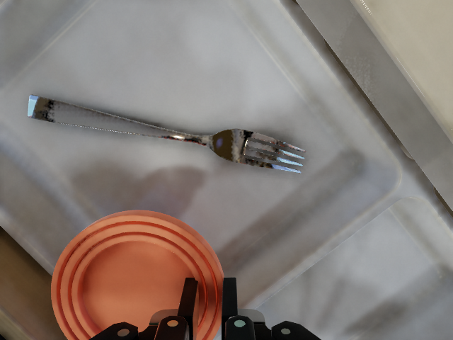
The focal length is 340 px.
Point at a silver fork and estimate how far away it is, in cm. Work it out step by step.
Location: (64, 112)
Endpoints: (28, 107), (304, 157)
Span in pixels = sqrt((304 - 28)**2 + (157 - 107)**2) = 280 px
Real span ~ 20.2 cm
Depth = focal length * real span / span in pixels = 340 * 20.2 / 280 = 24.5 cm
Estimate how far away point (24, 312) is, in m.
0.19
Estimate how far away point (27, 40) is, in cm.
22.9
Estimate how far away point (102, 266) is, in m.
0.18
